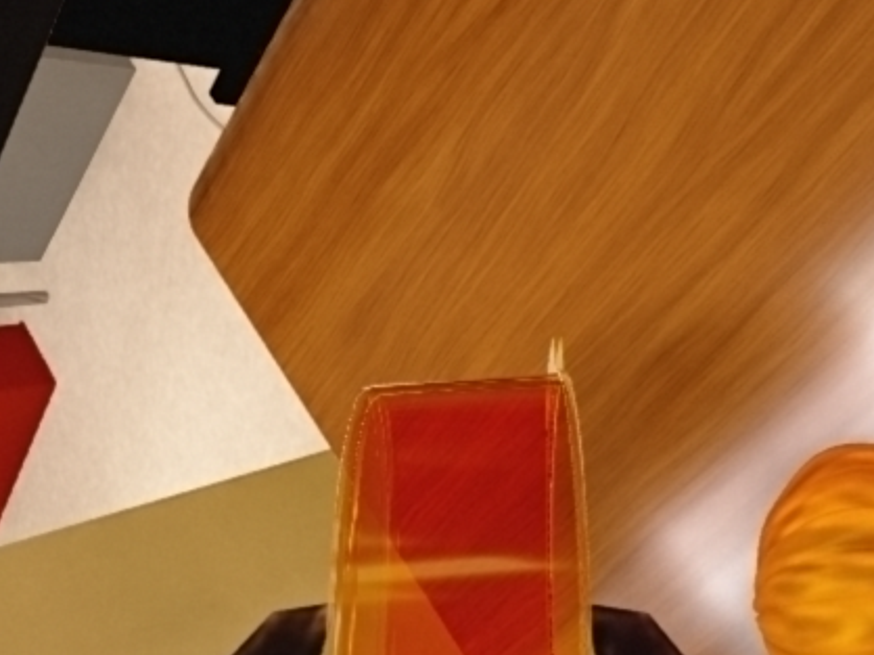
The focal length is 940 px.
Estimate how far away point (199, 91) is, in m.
1.420
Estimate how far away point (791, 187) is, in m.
0.221
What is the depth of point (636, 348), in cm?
24.8
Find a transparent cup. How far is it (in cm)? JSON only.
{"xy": [500, 643], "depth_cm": 14.2}
